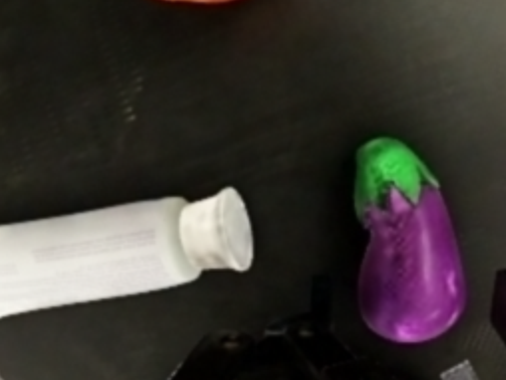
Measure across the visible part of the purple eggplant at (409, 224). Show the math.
True span ≈ 6.9 cm
Opposite edges: (406, 147), (414, 341)
Span in the image = √((414 - 406)² + (341 - 147)²) = 194 px
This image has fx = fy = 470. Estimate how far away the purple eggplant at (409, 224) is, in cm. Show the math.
Distance from the camera = focal length · true span / span in the image = 470 · 6.9 / 194 = 16.7 cm
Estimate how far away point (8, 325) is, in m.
0.204
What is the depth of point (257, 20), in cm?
17.5
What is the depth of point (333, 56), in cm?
17.7
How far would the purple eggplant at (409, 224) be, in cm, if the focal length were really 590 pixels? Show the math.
Distance from the camera = focal length · true span / span in the image = 590 · 6.9 / 194 = 21.0 cm
